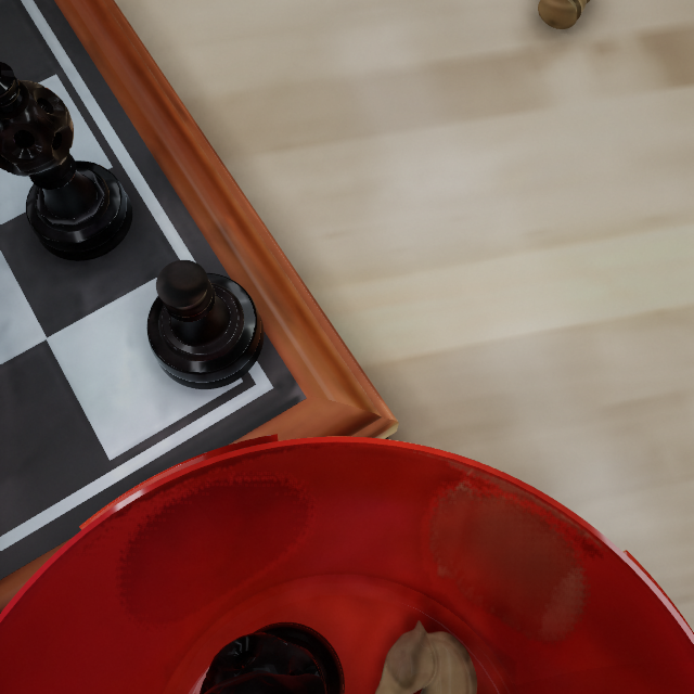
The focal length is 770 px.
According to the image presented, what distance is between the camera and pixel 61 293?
0.216 metres

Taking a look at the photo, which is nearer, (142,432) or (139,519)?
(139,519)

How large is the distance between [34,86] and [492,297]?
0.141 meters

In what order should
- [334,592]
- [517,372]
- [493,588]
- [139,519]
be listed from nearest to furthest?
[139,519] → [493,588] → [334,592] → [517,372]

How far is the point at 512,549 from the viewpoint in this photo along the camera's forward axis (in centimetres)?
16.6

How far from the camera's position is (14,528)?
194 mm

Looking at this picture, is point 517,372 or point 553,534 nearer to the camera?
point 553,534

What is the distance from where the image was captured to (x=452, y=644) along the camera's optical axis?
19.4 centimetres

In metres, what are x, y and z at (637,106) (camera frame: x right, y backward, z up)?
(0.100, -0.265, 0.083)

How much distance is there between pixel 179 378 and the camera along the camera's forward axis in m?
0.204

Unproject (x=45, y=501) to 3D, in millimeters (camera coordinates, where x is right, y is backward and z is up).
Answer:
(-77, -196, -39)

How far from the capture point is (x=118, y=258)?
0.720 feet

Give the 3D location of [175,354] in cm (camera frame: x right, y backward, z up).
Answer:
(-4.4, -19.8, -0.2)

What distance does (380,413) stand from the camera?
210 millimetres

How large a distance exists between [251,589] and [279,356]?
6.2cm

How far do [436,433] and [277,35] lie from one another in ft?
0.506

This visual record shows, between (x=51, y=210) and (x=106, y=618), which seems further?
(x=51, y=210)

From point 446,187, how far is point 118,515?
0.161 m

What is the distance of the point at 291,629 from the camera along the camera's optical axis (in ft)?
0.634

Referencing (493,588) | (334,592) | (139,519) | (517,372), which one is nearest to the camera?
(139,519)

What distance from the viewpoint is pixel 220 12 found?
27.8cm

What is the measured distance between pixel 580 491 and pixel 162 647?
121mm

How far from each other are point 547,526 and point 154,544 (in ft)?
0.262
